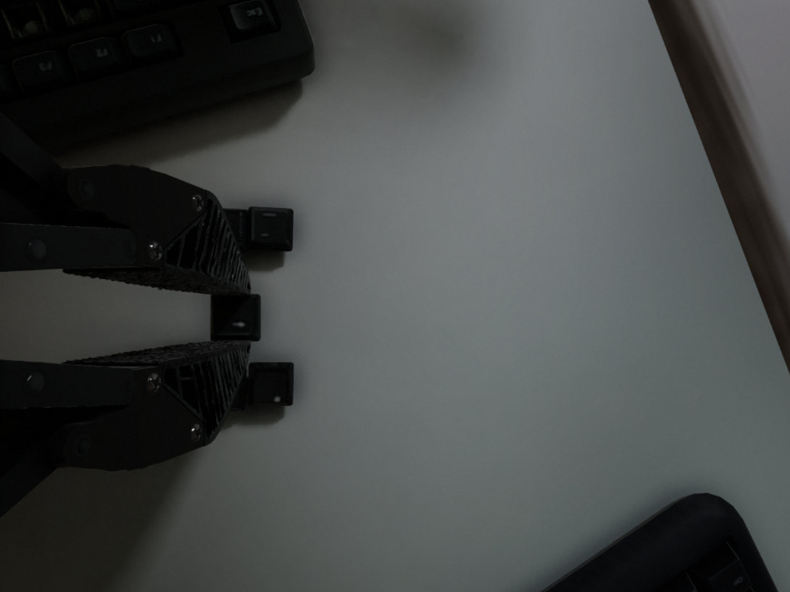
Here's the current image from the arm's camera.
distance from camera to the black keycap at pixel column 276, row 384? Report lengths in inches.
8.3 in.
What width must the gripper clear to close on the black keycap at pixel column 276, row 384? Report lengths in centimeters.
1.8 cm.
